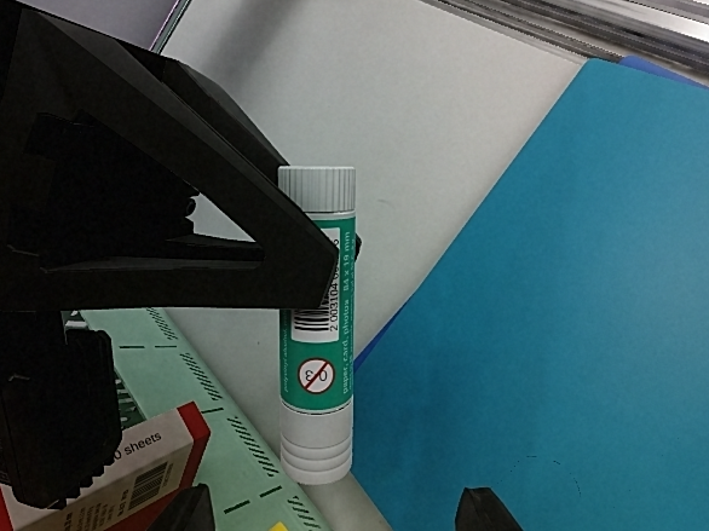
Query: Tell me the up/down offset of the glue stick at (327, 384) relative to the end effector's line of sight in the wrist image. No need to be exact.
Result: up 0.01 m
Query: Work out how far the glue stick at (327, 384) is from the camera's viewpoint. No need to be exact.
Result: 0.11 m
Query: the move, not forward, that aims the claw at pixel (57, 325)? No need to be exact.
Result: left 0.09 m, then up 0.01 m
Query: Is pixel (460, 266) left or right of the robot hand?
Result: right
Query: What's the distance from the claw tips to pixel (307, 519)? No need to be exact.
Result: 0.27 m
Query: How far in the gripper's pointing direction does pixel (460, 266) lie beyond the fingertips? No need to be exact.
Result: 0.20 m
Query: How much further along its pointing direction must the tool tip go to reach the level of pixel (57, 325)? No need to be exact.
Result: 0.05 m
